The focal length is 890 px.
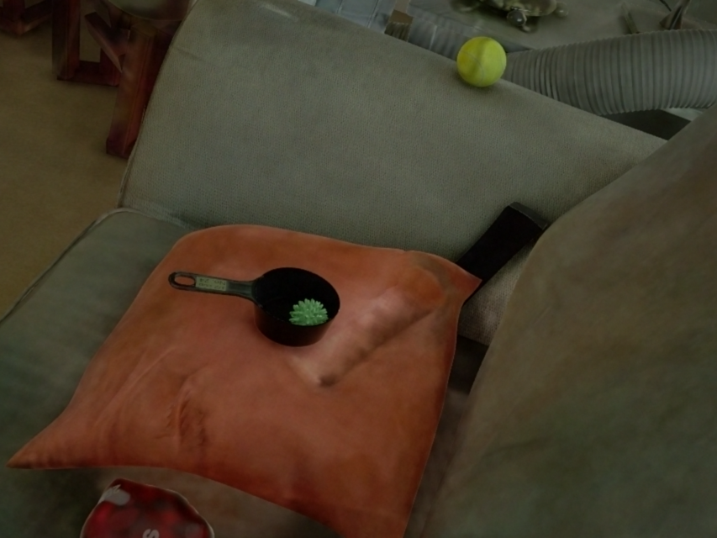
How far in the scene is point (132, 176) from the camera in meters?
1.258

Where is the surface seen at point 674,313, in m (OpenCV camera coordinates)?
(0.263, 0.037, 0.747)

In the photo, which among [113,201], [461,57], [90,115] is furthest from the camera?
[90,115]

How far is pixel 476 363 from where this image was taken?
1.167 m

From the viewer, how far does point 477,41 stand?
1.164m

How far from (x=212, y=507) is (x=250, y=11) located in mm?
679

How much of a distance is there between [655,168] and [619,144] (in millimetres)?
147

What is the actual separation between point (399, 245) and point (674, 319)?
49.4 centimetres

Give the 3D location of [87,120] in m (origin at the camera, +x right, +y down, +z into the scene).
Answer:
(-0.657, -0.360, 2.151)

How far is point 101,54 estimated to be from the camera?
7.346 ft

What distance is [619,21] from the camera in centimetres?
165.6

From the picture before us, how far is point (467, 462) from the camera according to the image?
82.3 centimetres

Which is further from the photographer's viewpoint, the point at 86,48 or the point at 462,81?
the point at 86,48

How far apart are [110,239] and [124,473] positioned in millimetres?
384

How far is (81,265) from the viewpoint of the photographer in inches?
44.43

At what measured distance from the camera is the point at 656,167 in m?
1.032

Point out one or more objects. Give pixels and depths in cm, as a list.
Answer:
- yellow tennis ball (487, 54): 115.5 cm
- black measuring cup (276, 296): 92.6 cm

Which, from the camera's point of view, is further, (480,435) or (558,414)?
(480,435)
